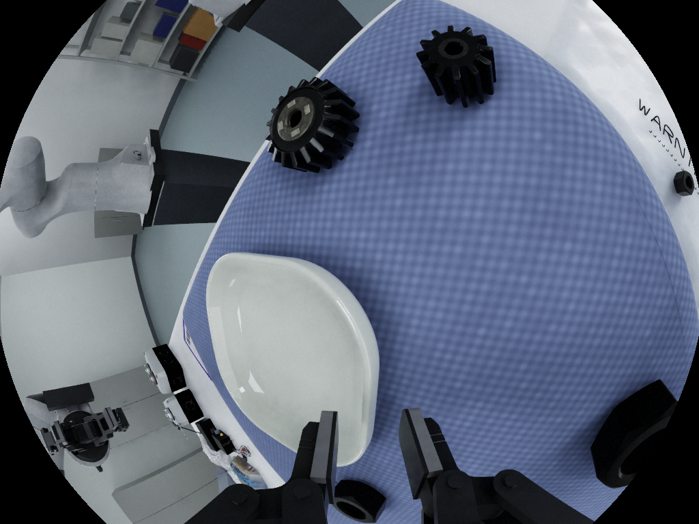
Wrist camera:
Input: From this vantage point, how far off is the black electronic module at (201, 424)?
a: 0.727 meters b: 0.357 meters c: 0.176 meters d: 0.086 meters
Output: b: 0.357 meters
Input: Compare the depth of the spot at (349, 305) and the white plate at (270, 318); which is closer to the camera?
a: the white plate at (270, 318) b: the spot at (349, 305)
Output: b: the spot at (349, 305)
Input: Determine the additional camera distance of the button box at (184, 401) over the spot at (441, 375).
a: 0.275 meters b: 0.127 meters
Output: a: 0.275 meters
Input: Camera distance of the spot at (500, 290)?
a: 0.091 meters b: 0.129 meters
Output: a: 0.091 meters
